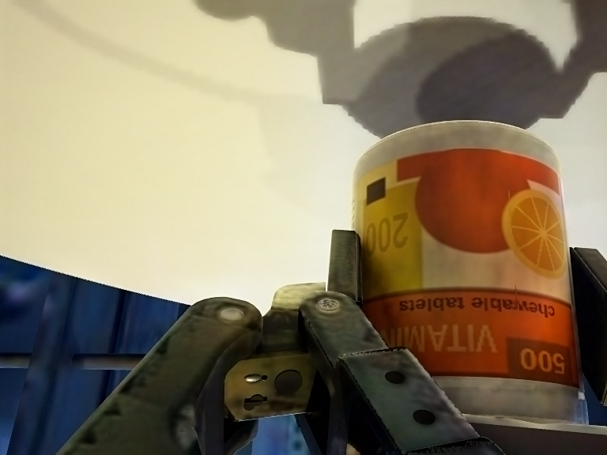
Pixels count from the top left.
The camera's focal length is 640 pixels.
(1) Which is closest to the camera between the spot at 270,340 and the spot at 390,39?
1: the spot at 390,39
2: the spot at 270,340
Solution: 2
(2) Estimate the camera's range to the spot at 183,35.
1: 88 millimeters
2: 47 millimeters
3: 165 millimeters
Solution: 3
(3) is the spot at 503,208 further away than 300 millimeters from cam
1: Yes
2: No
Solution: 2
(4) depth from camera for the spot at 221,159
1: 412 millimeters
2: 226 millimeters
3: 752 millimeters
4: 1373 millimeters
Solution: 2
